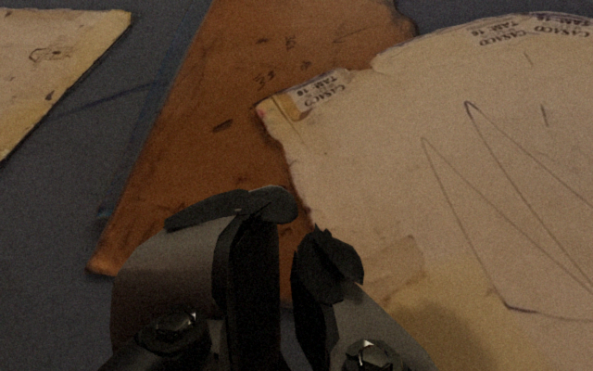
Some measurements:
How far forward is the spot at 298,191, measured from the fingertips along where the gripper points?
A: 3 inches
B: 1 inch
A: 3 inches
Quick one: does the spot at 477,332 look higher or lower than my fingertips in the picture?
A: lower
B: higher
A: lower
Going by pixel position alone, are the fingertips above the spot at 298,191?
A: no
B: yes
A: no
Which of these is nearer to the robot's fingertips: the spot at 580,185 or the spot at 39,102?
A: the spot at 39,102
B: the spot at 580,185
B: the spot at 580,185
